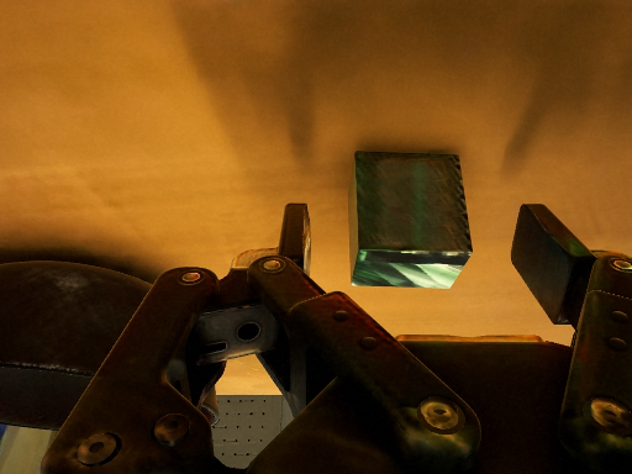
**Question:** How close are the fingertips to the surface at (284,166), distance-wise?
**Answer:** 52 mm

**Question:** In the hand cam, gripper up or down to aim squarely at the surface at (335,161)?
**Answer:** up

**Question:** How far should you strafe to line up with the surface at (31,200)?
**Answer:** left by 154 mm

**Question:** To center the gripper on the surface at (335,161), go left or right?
**Answer:** left

